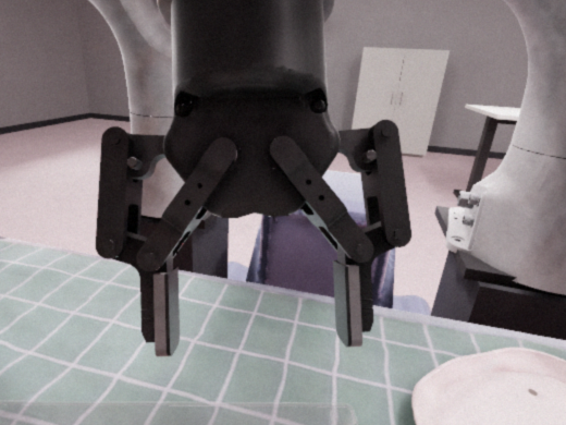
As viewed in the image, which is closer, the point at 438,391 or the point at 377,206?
the point at 377,206

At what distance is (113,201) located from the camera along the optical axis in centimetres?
14.9

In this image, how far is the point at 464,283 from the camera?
459mm

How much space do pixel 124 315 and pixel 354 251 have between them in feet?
0.791

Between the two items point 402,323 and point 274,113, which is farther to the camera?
point 402,323

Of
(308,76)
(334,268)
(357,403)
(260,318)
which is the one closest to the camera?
(308,76)

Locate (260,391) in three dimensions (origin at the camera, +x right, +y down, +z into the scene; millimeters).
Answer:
(-17, 128, 252)

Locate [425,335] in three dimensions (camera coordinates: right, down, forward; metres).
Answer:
(0.126, 0.109, 0.323)

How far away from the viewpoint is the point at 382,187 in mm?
162

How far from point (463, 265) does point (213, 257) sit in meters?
0.362

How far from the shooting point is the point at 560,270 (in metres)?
0.388

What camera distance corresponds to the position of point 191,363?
269 millimetres

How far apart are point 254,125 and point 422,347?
25.4 centimetres

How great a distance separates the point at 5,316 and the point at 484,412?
386 mm

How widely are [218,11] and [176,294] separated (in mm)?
129

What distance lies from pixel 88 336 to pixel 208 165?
0.226 meters

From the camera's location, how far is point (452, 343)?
0.316 metres

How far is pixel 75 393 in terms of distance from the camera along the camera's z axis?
231mm

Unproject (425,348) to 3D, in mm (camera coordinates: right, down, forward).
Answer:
(120, 115, 307)

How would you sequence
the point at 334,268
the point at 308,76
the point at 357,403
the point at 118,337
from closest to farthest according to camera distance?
the point at 308,76, the point at 334,268, the point at 357,403, the point at 118,337

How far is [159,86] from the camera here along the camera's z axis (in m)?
0.426

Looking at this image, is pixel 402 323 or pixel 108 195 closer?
pixel 108 195

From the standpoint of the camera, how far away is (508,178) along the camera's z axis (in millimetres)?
412
